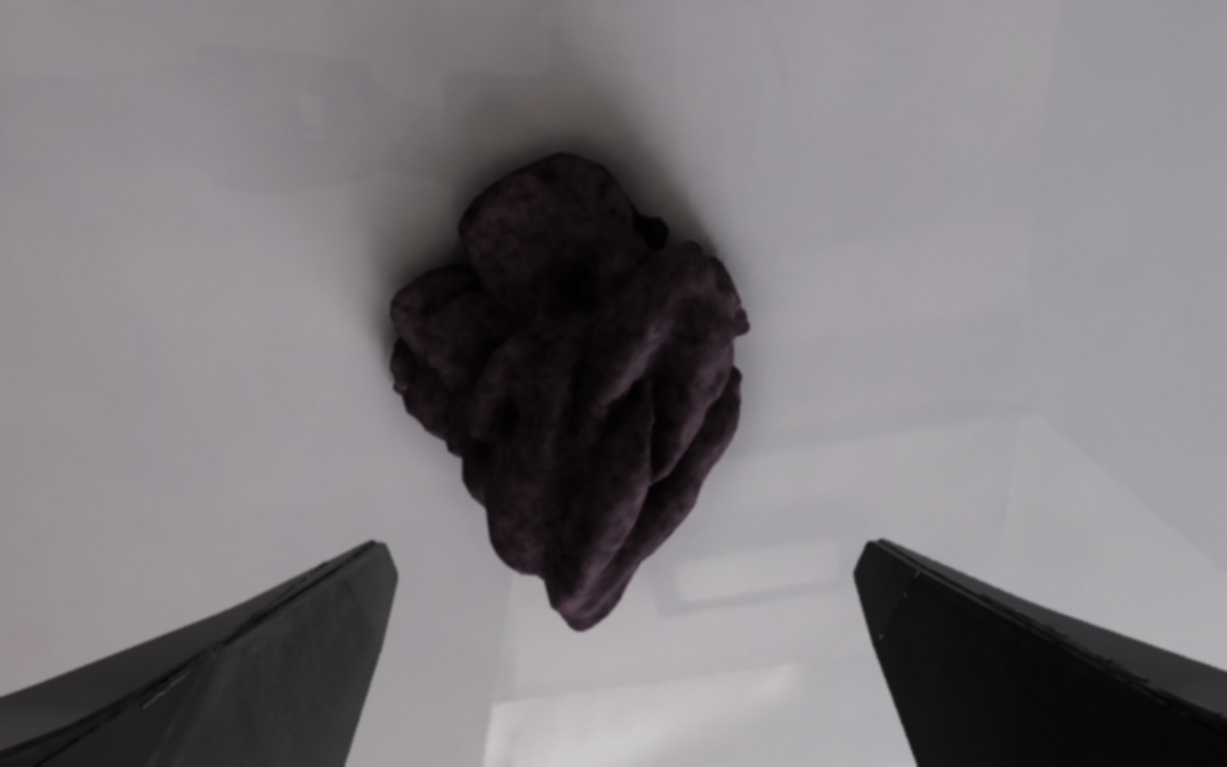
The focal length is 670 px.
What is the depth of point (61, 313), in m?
0.17
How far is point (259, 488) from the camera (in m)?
0.19
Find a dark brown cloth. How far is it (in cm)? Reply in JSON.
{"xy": [548, 373], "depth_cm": 14.2}
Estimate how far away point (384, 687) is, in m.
0.23
